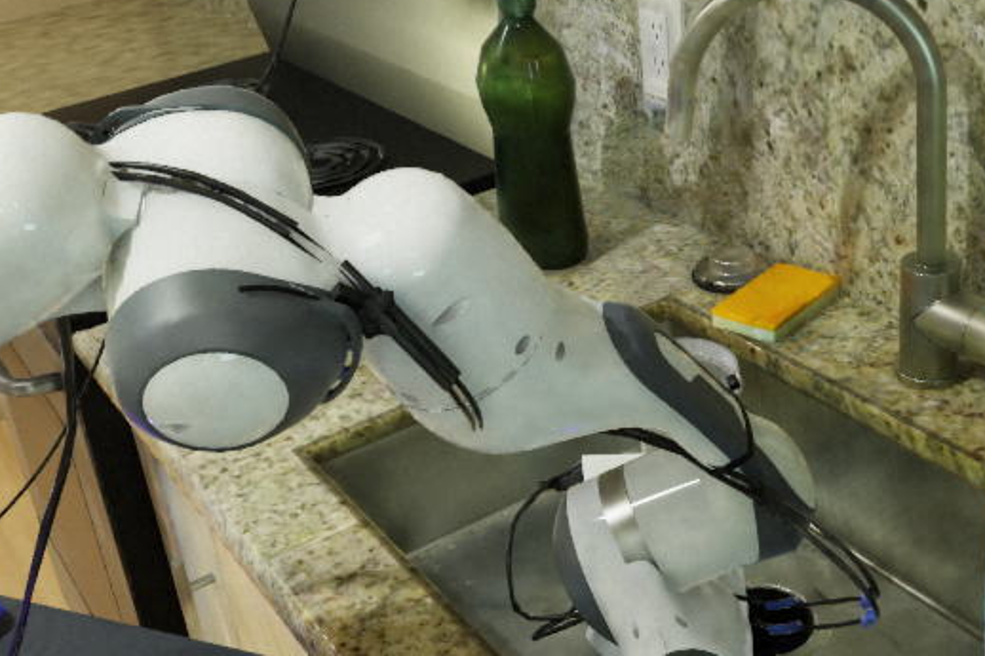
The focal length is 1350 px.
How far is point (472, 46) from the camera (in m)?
1.611
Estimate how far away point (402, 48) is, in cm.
176.0
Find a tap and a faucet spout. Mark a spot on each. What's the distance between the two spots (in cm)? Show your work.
Tap: pixel (936, 320), depth: about 108.5 cm
Faucet spout: pixel (936, 128), depth: about 104.0 cm
Offset in the image plane: about 15.0 cm
Depth offset = 108.5 - 104.0 = 4.5 cm
Distance = sqrt(offset in the image plane^2 + depth offset^2) = sqrt(15.0^2 + 4.5^2) = 15.7 cm
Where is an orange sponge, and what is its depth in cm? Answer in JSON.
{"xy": [748, 307], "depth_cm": 125.1}
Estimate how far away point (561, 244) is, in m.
1.390
